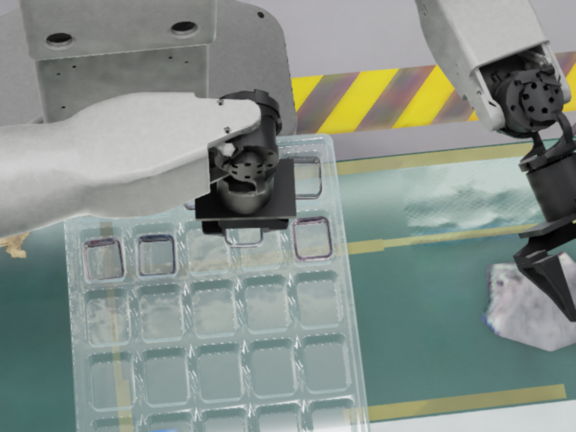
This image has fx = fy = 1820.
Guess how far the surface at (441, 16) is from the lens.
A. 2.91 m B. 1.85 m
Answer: B. 1.85 m
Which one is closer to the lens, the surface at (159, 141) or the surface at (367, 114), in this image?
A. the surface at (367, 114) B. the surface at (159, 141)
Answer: B. the surface at (159, 141)
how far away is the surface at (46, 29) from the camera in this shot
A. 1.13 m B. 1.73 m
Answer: B. 1.73 m
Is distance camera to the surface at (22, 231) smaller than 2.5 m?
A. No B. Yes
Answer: B. Yes
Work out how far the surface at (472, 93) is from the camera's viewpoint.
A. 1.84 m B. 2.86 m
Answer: A. 1.84 m
